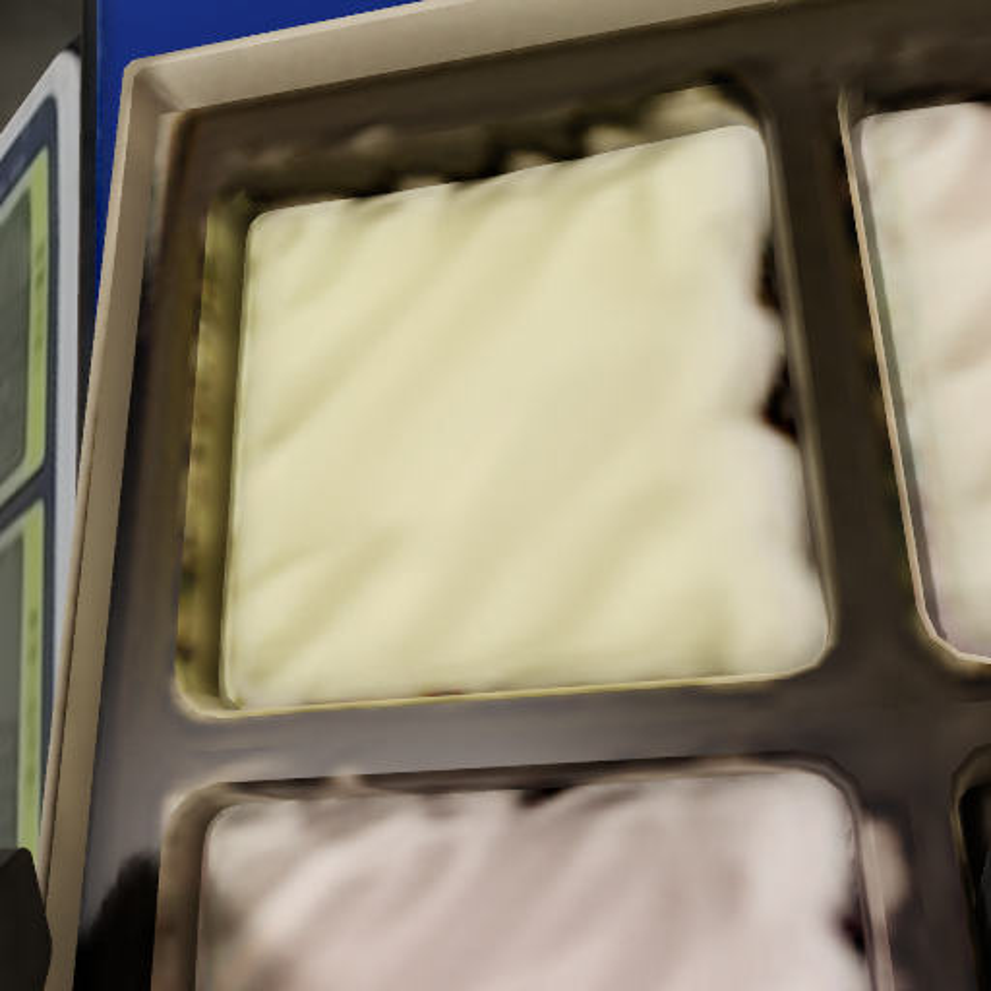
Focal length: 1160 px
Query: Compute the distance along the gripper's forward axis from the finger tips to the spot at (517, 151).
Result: roughly 6.9 cm
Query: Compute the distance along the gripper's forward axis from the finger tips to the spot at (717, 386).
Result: roughly 4.3 cm
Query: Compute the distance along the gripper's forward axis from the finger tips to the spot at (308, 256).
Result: roughly 6.7 cm
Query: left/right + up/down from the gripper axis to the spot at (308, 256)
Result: left by 2.6 cm, up by 4.4 cm
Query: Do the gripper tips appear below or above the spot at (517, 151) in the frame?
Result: below
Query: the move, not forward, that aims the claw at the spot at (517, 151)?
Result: right by 0.1 cm, up by 5.7 cm
